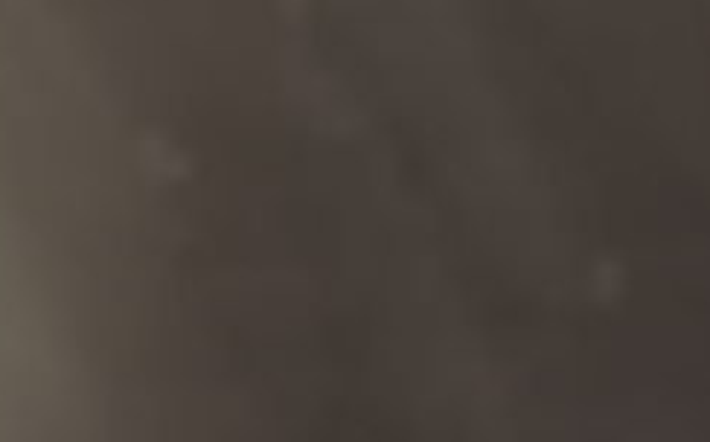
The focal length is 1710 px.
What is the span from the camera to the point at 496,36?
0.109 metres

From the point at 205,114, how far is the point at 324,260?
0.041 ft

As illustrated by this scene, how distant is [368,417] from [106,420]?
0.058ft

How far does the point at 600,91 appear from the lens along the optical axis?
110mm

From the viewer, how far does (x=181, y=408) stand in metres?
0.115

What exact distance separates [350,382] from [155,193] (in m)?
0.018

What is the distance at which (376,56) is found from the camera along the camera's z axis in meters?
0.110

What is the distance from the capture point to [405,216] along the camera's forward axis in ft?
0.367

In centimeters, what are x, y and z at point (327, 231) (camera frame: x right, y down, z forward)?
(-0.2, 0.1, 11.2)

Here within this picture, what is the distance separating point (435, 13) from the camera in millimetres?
109

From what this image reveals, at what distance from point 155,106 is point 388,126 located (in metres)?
0.015

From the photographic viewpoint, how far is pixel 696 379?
0.376ft

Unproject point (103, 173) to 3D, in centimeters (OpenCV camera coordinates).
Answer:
(-1.7, -0.3, 11.1)

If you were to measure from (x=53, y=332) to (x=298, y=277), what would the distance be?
17 millimetres

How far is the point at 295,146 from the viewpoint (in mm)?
111

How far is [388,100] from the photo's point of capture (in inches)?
4.34

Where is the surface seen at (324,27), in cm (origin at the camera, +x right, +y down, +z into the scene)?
(-0.2, -1.2, 10.9)
